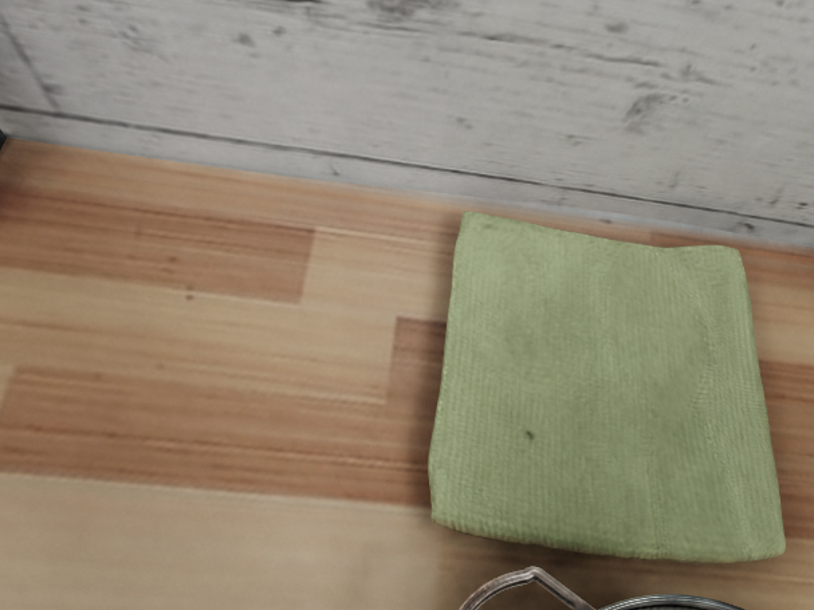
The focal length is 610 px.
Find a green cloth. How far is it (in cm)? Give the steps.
Location: (659, 357)
Edges: (442, 372), (766, 412)
Span in the image = √((766 − 442)² + (412 − 372)²) = 326 px
Physical span ≈ 10.4 cm
Depth = focal length × physical span / span in the image = 610 × 10.4 / 326 = 19.5 cm
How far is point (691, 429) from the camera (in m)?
0.187
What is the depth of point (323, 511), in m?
0.170
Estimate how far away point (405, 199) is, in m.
0.217
